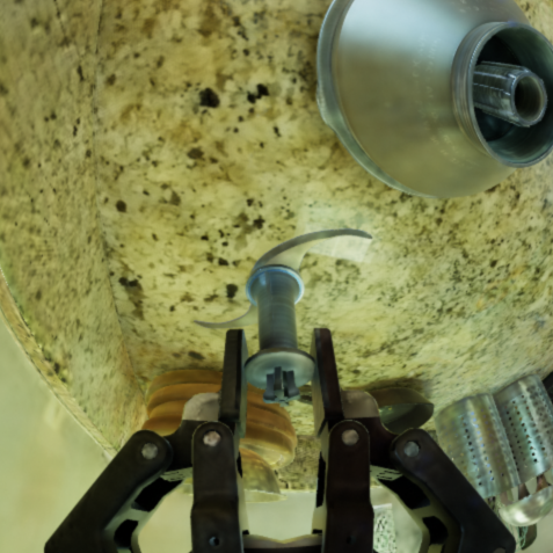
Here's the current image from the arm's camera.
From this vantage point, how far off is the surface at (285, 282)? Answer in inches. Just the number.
5.2
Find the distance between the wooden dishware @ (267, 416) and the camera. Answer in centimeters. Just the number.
28.5
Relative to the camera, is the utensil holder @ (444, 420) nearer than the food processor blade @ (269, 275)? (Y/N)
N
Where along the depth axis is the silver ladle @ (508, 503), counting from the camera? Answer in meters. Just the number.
0.226
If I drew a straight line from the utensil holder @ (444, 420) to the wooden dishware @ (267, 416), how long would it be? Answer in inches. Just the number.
12.8
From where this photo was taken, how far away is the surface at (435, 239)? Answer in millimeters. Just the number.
200
